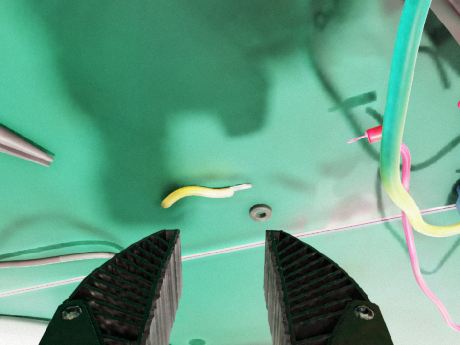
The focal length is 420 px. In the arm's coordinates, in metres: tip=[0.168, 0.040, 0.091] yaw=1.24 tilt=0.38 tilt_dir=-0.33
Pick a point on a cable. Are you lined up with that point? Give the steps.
Cable: at (56, 259)
Where the gripper would land: (226, 97)
Offset right in the picture ≈ -0.131 m
Offset up in the picture ≈ -0.134 m
Picture right, in the arm's axes = (cos(yaw), sin(yaw)) = (cos(1.24), sin(1.24)) = (0.325, 0.946)
Picture up, in the arm's axes = (-sin(yaw), cos(yaw)) = (-0.946, 0.325)
Move = offset right × picture right + offset up × picture up = -0.131 × (0.325, 0.946) + (-0.134) × (-0.946, 0.325) = (0.084, -0.167) m
Target = tip + move = (0.168, 0.040) + (0.084, -0.167) = (0.252, -0.127) m
Length of the move = √(0.084² + (-0.167)²) = 0.187 m
Lined up (within 0.02 m)? 0.187 ≥ 0.02, so no
